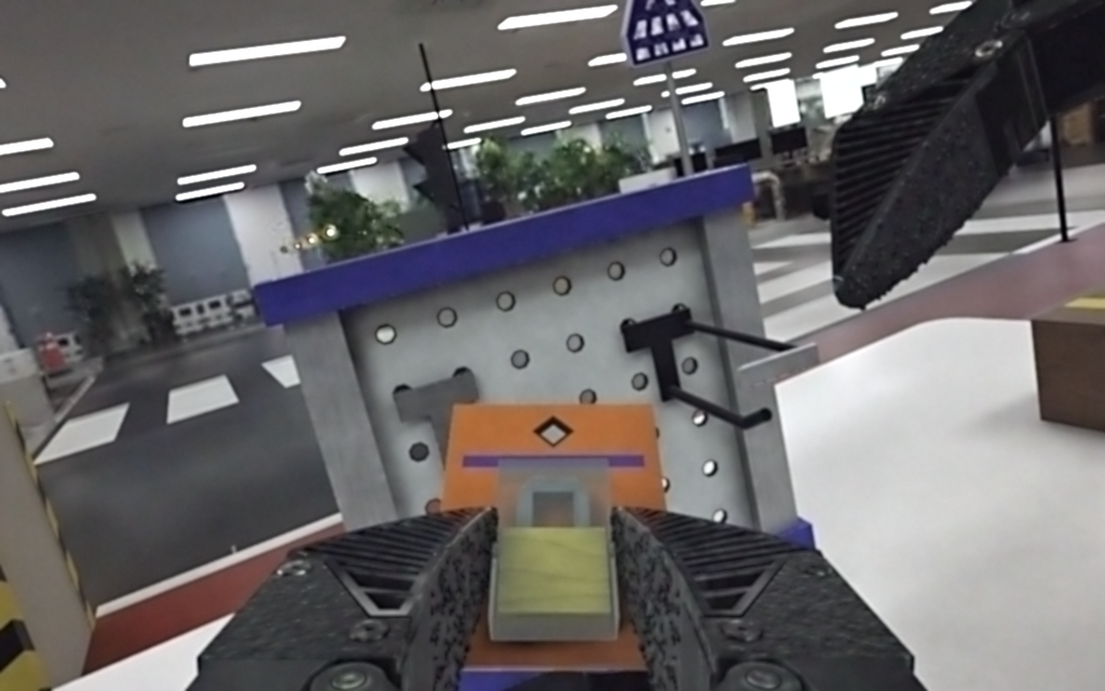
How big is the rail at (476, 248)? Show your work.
Real size: about 20.5 cm
Edge pixels: (259, 306), (752, 177)
Size in pixels = sqrt((752 - 259)^2 + (306 - 177)^2) = 510 px
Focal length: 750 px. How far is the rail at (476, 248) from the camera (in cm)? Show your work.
Depth = focal length * real size / size in pixels = 750 * 20.5 / 510 = 30.1 cm
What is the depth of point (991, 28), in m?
0.175
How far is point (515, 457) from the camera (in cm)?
18.9
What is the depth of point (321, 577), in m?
0.111
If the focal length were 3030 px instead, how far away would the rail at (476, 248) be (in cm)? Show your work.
Depth = focal length * real size / size in pixels = 3030 * 20.5 / 510 = 121.8 cm
